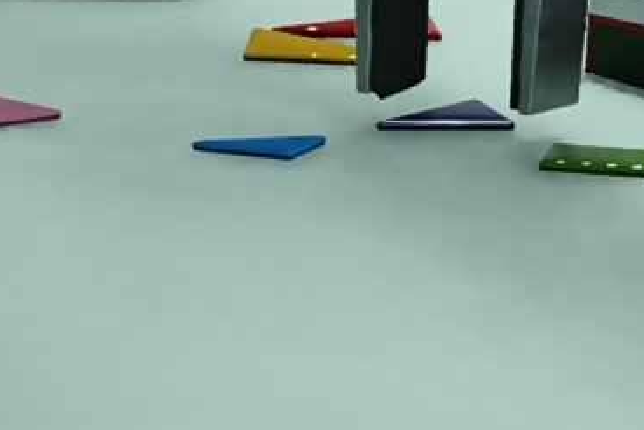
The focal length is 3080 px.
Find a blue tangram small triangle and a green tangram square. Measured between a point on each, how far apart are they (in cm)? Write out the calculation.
Blue tangram small triangle: pixel (288, 145), depth: about 82.8 cm
Green tangram square: pixel (587, 161), depth: about 82.9 cm
Offset in the image plane: about 8.0 cm
Depth offset = 82.9 - 82.8 = 0.1 cm
Straight-line distance = sqrt(offset in the image plane^2 + depth offset^2) = sqrt(8.0^2 + 0.1^2) = 8.0 cm
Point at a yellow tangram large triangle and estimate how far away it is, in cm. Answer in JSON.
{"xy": [320, 55], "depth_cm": 98.6}
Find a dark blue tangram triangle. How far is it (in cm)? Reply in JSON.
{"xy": [444, 119], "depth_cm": 88.1}
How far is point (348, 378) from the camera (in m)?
0.61
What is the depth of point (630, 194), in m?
0.81
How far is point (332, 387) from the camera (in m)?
0.60
